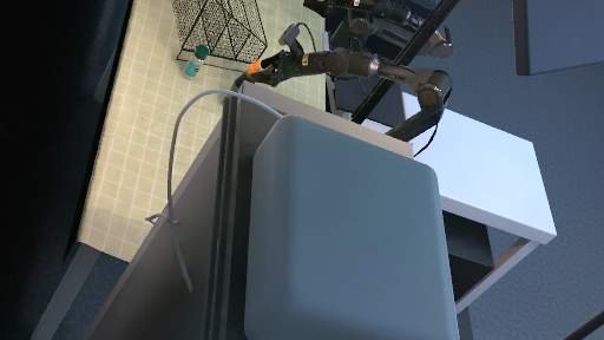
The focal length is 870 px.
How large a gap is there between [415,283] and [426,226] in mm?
115

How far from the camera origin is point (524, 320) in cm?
357.1

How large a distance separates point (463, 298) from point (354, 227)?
187.3 centimetres

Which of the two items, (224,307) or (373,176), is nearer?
(224,307)

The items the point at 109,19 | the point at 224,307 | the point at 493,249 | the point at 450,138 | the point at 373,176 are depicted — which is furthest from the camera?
the point at 493,249

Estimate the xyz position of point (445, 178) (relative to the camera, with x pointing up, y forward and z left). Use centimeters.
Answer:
(-2.6, 260.1, -42.6)

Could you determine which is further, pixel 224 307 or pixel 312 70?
pixel 312 70

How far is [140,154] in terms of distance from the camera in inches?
82.89

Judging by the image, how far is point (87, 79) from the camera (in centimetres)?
324.1

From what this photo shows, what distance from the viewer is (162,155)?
213.6 centimetres

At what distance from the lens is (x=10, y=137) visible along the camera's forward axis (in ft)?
9.54

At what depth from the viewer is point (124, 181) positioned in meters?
2.03

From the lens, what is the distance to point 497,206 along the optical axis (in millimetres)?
2641

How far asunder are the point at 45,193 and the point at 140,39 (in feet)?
2.47

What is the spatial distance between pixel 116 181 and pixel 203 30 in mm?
671

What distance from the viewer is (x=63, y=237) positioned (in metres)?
2.76

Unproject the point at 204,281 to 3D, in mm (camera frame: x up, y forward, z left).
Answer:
(-163, 1282, 143)
